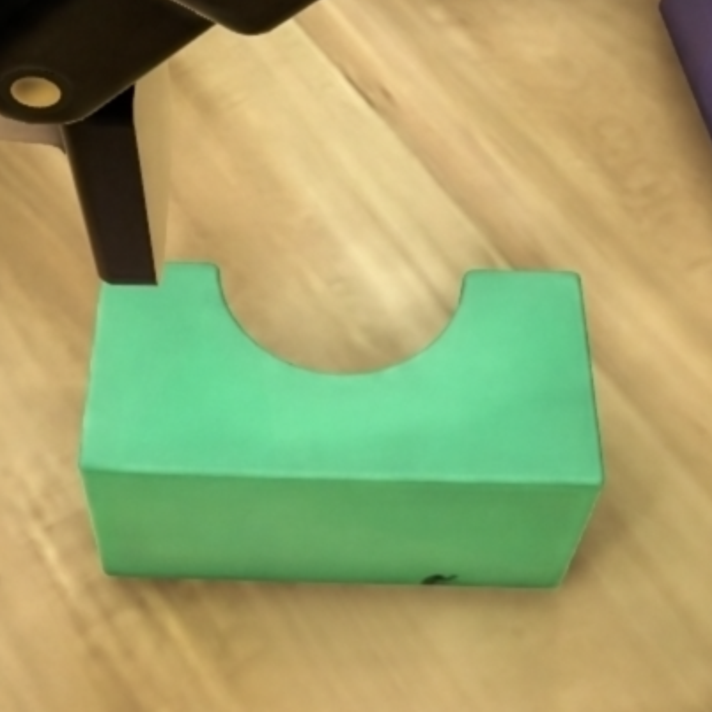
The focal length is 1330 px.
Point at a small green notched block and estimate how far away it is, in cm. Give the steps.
Position in the image: (434, 436)
Edges: (83, 418), (598, 431)
Apparent span = √((598 - 83)² + (431 - 418)²) = 515 px
True span ≈ 7.4 cm
Distance = focal length · true span / apparent span = 1330 · 7.4 / 515 = 19.1 cm
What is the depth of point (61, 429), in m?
0.236
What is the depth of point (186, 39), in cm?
10.1
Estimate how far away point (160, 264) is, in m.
0.149
